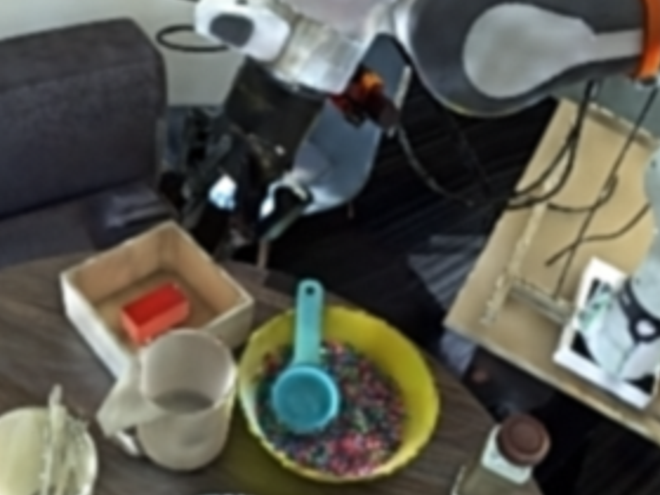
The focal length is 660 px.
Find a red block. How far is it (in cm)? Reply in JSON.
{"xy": [140, 326], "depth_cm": 60.6}
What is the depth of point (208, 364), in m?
0.546
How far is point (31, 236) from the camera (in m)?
1.539
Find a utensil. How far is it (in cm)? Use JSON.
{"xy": [302, 408], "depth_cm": 58.1}
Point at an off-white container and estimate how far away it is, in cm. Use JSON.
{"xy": [192, 401], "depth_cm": 58.5}
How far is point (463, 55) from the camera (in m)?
0.370
